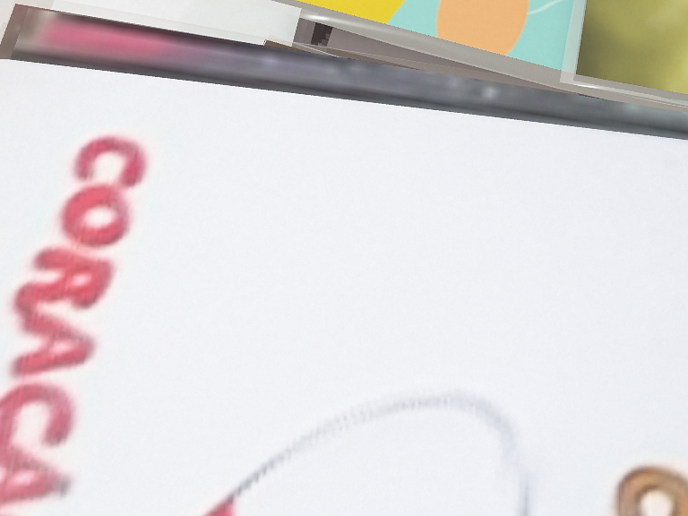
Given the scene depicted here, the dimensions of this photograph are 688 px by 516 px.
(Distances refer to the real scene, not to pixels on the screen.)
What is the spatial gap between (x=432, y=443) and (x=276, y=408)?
30 mm

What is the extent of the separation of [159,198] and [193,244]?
0.041 ft

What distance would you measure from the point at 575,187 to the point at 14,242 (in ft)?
0.38

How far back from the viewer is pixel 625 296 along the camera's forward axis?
196mm

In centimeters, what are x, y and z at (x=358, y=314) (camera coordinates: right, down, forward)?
(0.3, 1.1, 19.5)

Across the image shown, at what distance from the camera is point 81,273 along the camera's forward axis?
19.8cm

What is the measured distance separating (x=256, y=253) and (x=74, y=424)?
0.159 ft

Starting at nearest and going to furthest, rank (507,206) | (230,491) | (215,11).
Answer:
(230,491)
(507,206)
(215,11)

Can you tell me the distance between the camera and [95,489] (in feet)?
0.60

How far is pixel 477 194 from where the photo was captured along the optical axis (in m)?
0.20

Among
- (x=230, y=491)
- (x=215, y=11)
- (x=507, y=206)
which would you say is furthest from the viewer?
(x=215, y=11)

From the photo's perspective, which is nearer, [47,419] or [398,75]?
[47,419]

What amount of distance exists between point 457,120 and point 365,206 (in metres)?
0.03

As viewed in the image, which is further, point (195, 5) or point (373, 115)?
point (195, 5)

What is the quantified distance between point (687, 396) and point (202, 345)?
9.4 cm

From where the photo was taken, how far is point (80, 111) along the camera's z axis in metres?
0.21

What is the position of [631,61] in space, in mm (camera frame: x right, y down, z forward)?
(77, -53, 264)

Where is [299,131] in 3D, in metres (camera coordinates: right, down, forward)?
(-0.009, -0.027, 0.209)

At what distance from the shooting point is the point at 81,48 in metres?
0.22

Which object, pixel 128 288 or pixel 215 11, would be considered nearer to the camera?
pixel 128 288

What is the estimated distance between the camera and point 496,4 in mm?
274

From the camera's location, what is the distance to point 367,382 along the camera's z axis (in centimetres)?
19.0

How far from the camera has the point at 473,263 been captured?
0.652 feet
